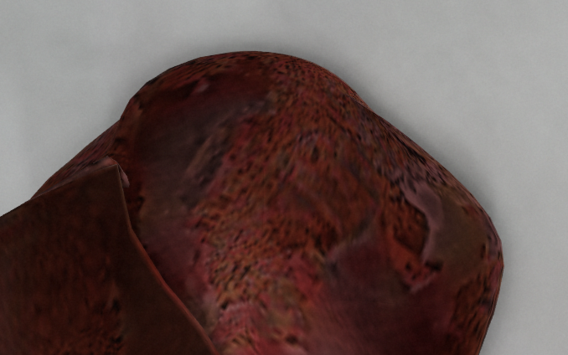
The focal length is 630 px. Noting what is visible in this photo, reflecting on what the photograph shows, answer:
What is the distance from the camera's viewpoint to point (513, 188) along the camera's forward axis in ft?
0.708

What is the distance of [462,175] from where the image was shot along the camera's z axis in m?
0.218

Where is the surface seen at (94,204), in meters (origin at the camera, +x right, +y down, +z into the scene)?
(-0.048, 0.007, 0.159)

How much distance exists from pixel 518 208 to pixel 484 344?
1.87 inches

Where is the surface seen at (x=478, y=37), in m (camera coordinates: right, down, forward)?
(0.069, -0.050, 0.223)

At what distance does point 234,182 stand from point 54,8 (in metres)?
0.110

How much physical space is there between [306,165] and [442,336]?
0.068 m

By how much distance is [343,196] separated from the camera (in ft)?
0.672

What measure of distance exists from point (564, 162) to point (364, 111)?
0.071 metres

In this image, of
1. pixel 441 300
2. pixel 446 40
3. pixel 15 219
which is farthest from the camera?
pixel 446 40

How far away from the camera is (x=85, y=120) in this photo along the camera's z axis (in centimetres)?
23.6

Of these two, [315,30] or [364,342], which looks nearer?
[364,342]

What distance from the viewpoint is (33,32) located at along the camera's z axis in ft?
0.796

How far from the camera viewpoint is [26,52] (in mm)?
242

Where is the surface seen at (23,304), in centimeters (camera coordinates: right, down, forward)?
(-6.2, 3.0, 14.9)

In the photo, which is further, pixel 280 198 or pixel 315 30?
pixel 315 30

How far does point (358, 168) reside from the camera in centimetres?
20.5

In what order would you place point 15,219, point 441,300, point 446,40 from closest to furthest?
point 15,219 < point 441,300 < point 446,40

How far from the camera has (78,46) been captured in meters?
0.240

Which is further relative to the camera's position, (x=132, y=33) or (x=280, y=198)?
(x=132, y=33)

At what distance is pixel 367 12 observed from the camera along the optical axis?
0.229m

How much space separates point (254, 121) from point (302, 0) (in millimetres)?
61
